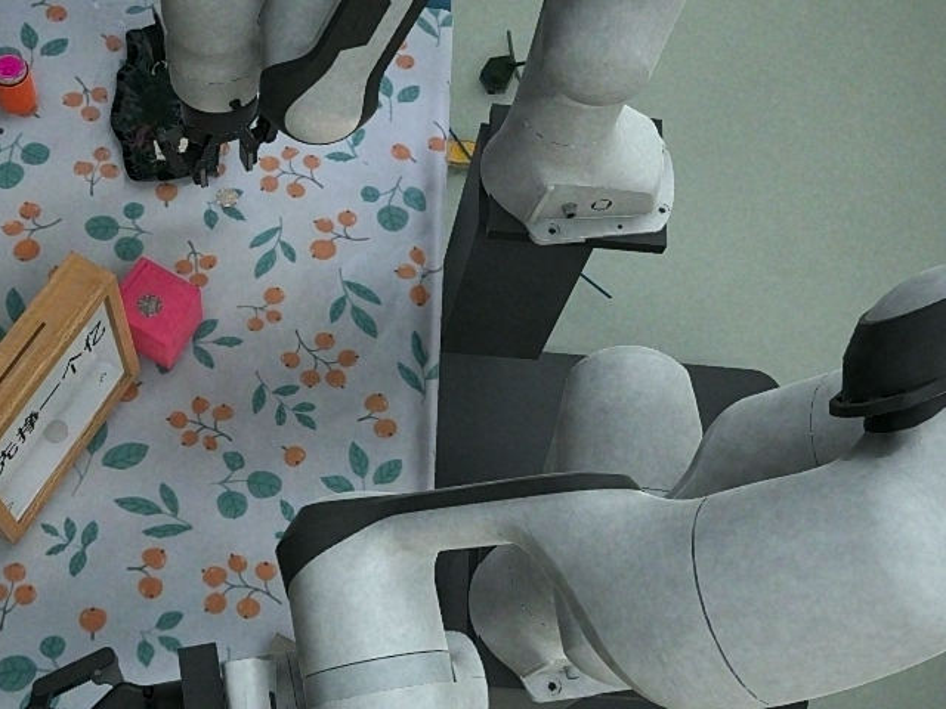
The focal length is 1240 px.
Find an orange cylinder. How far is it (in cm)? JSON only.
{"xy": [21, 99], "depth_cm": 139.3}
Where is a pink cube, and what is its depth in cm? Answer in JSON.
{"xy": [181, 296], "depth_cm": 126.5}
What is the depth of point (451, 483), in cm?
186.9
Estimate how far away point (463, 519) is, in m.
0.73
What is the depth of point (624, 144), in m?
1.33
